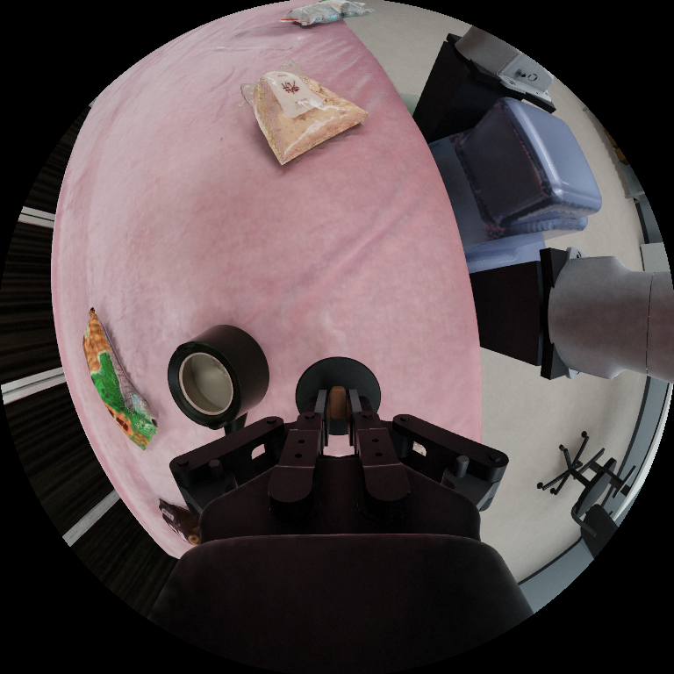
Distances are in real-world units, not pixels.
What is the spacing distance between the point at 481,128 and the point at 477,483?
496 millimetres

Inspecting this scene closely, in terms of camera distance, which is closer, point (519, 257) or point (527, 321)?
point (527, 321)

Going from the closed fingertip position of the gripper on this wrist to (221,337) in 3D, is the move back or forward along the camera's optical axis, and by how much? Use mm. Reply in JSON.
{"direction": "forward", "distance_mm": 40}

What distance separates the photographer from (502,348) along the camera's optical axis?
315 mm

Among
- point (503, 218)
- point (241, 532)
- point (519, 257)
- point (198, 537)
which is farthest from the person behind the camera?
point (519, 257)

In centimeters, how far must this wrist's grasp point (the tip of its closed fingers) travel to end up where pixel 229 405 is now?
10.2

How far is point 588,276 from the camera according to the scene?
15.1 centimetres

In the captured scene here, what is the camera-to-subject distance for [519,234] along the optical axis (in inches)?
12.39

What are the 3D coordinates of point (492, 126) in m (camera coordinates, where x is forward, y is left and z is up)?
(0.210, -0.256, 0.346)

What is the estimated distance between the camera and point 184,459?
6.5 cm

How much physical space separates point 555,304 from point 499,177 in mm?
240

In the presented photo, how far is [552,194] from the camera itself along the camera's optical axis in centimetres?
18.2

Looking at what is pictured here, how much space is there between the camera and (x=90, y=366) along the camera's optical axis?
6.87 inches

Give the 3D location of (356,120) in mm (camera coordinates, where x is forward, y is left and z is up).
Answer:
(176, -21, 233)

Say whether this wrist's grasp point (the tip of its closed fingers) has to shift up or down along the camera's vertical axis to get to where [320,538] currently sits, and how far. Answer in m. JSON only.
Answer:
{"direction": "up", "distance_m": 0.019}

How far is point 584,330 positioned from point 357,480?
290 millimetres

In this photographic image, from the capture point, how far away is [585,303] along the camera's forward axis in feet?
0.50

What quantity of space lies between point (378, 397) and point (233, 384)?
4.58 inches

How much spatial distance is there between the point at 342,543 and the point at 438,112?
63.9cm

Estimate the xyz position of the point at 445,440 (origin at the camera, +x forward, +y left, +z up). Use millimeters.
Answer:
(82, -44, -42)

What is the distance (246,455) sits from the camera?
8.4 centimetres

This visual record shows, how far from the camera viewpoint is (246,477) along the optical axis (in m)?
0.08

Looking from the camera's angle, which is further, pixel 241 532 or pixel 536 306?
pixel 536 306

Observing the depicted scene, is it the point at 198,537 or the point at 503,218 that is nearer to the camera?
the point at 198,537

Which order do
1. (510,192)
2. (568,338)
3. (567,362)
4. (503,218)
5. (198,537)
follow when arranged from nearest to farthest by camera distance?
1. (568,338)
2. (567,362)
3. (198,537)
4. (510,192)
5. (503,218)

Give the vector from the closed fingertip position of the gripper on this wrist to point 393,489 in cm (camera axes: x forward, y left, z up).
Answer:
(-9.8, -1.4, 0.6)

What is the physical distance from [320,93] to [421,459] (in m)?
0.33
